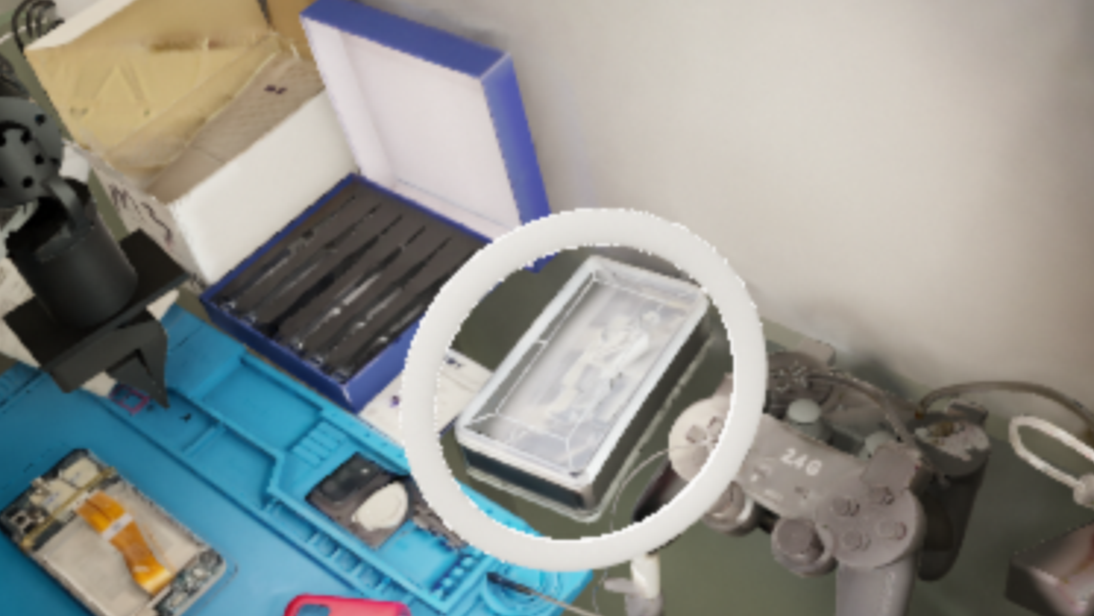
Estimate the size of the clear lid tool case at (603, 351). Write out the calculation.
Physical size: about 16.2 cm
Edge pixels: (512, 492), (654, 273)
Size in pixels = sqrt((654 - 512)^2 + (492 - 273)^2) = 261 px
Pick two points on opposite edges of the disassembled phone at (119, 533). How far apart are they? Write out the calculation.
Physical size: about 7.2 cm
Edge pixels: (70, 589), (151, 498)
Size in pixels = sqrt((151 - 70)^2 + (589 - 498)^2) = 122 px
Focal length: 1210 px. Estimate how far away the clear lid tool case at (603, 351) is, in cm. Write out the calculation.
Distance = focal length * physical size / size in pixels = 1210 * 16.2 / 261 = 75.1 cm
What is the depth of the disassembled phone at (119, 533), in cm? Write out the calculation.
Distance = focal length * physical size / size in pixels = 1210 * 7.2 / 122 = 71.4 cm
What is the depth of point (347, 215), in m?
0.88
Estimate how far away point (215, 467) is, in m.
0.77
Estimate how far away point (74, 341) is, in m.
0.71
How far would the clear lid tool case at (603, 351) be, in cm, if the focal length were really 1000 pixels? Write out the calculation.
Distance = focal length * physical size / size in pixels = 1000 * 16.2 / 261 = 62.1 cm
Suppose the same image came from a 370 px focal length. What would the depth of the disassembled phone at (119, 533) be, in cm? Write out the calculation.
Distance = focal length * physical size / size in pixels = 370 * 7.2 / 122 = 21.8 cm
